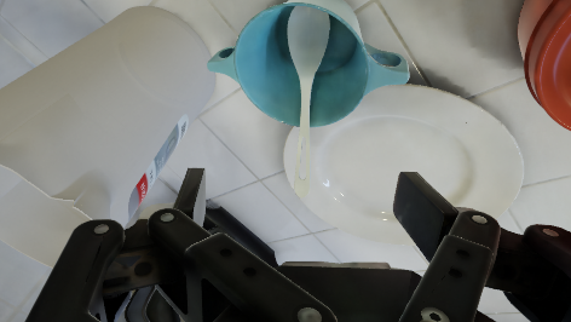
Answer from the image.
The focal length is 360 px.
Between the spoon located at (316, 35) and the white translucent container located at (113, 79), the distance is 15.6cm.
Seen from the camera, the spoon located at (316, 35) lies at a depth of 28.1cm.
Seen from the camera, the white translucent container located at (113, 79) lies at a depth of 23.9cm.
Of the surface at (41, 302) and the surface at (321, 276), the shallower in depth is the surface at (41, 302).
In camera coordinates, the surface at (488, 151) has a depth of 31.3cm.
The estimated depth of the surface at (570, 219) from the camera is 36.5cm.
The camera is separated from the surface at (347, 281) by 9.4cm.
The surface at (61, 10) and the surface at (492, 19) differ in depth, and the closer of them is the surface at (492, 19).
